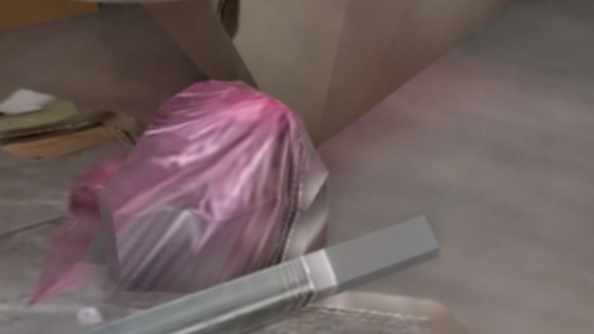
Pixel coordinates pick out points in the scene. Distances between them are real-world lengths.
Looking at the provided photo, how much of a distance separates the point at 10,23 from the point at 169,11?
0.15m

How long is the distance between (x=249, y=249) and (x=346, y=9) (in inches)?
8.69

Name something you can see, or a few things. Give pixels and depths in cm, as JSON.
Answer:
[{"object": "pink plastic bag", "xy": [260, 171], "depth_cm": 70.2}]

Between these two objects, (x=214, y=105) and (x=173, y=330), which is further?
(x=214, y=105)

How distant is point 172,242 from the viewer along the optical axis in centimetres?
70.6

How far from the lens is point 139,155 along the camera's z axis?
0.71 meters

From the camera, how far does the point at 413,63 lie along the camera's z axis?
94.2 centimetres

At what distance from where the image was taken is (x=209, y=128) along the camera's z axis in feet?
2.33

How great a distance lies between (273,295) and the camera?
704 millimetres

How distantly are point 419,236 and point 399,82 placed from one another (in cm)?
21.9

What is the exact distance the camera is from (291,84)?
0.83 metres

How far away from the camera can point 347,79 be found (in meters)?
0.87

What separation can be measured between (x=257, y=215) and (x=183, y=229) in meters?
0.05

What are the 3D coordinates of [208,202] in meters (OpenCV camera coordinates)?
(-0.055, 0.022, 0.702)

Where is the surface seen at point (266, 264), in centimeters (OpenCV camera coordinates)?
(-2.0, 6.4, 73.2)

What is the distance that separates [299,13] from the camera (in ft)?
2.71
